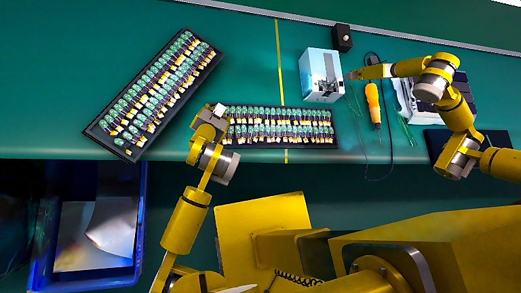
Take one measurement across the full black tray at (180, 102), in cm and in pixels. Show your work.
True size ≈ 16.8 cm
Edges: (136, 76), (178, 111)
Size in the image = √((178 − 136)² + (111 − 76)²) = 55 px
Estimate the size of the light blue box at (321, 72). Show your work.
True size ≈ 20.7 cm
Edges: (318, 48), (325, 103)
Size in the image = √((325 − 318)² + (103 − 48)²) = 55 px
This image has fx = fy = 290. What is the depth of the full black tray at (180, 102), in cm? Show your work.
Depth = focal length × true size / size in the image = 290 × 16.8 / 55 = 88.6 cm
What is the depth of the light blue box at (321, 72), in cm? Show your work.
Depth = focal length × true size / size in the image = 290 × 20.7 / 55 = 109.1 cm
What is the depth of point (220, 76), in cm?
103.4
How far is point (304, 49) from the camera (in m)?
1.177
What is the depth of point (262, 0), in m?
1.188
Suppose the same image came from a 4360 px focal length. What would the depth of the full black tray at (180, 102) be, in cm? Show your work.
Depth = focal length × true size / size in the image = 4360 × 16.8 / 55 = 1331.8 cm
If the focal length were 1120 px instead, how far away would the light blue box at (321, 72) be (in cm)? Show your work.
Depth = focal length × true size / size in the image = 1120 × 20.7 / 55 = 421.5 cm
